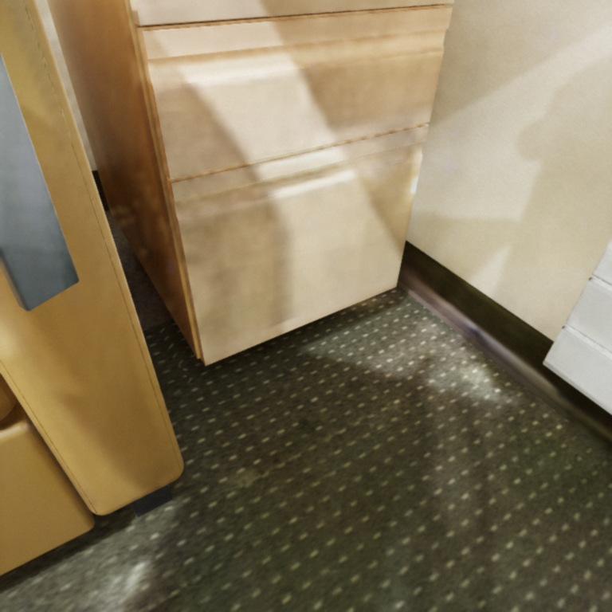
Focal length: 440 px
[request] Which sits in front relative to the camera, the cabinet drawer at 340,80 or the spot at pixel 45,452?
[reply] The spot at pixel 45,452.
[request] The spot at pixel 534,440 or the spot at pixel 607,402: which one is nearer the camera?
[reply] The spot at pixel 607,402.
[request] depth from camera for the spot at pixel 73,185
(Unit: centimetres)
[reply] 29.6 cm.
